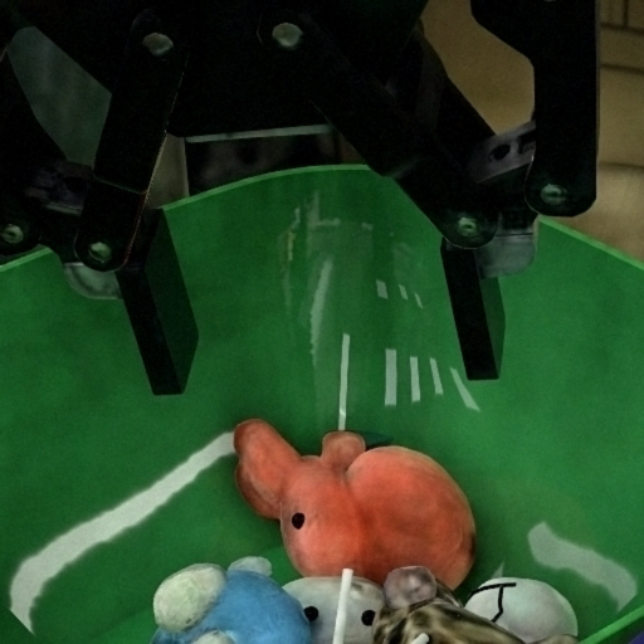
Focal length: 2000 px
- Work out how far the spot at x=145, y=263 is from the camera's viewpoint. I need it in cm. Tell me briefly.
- It's 42.5 cm away.
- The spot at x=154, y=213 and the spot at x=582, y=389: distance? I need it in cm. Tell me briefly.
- Around 11.9 cm.
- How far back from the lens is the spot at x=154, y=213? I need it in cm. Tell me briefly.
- 43.8 cm, roughly.
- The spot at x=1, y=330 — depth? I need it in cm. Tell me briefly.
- Depth: 48.9 cm.
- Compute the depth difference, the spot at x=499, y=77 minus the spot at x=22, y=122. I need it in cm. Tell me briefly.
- 27.8 cm.
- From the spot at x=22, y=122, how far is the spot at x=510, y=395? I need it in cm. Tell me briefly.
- About 14.8 cm apart.
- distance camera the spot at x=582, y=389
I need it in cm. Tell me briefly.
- About 48.7 cm from the camera.
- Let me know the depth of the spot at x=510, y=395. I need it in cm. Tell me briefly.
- 50.3 cm, roughly.
